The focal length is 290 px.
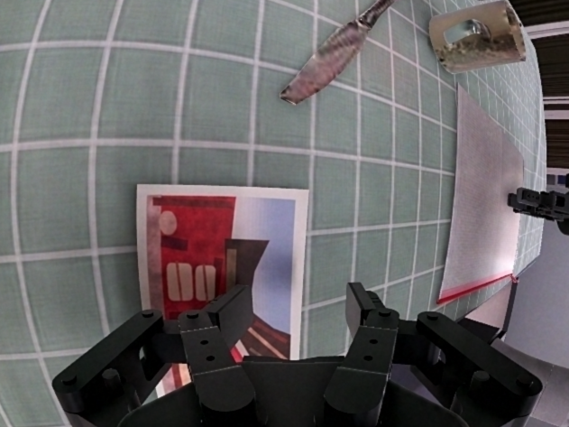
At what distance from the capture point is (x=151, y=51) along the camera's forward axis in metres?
0.116

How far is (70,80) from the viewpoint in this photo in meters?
0.098

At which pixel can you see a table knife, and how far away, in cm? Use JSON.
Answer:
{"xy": [341, 51], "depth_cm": 17.3}

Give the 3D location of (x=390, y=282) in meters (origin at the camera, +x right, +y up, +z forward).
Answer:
(0.086, -0.055, 0.222)

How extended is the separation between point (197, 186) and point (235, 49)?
7.6 centimetres

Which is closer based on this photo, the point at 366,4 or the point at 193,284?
the point at 193,284

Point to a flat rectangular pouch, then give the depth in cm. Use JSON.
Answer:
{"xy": [484, 236], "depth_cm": 32.5}

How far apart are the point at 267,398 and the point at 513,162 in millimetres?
535

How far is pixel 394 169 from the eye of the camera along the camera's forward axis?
21.2 cm

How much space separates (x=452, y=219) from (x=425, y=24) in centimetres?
20.4

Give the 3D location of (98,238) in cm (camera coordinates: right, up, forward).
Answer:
(-8.3, -1.0, 11.3)

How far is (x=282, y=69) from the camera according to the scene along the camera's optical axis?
0.154m

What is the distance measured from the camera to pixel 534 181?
517mm

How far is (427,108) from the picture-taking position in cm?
23.4

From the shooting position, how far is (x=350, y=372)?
59 millimetres

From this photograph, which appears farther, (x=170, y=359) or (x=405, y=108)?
(x=405, y=108)

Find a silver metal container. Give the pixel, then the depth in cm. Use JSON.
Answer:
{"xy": [485, 23], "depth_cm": 18.0}

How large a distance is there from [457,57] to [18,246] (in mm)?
355

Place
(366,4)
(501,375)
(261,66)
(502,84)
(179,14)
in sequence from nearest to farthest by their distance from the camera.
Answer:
1. (501,375)
2. (179,14)
3. (261,66)
4. (366,4)
5. (502,84)

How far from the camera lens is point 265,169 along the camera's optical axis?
0.508 ft
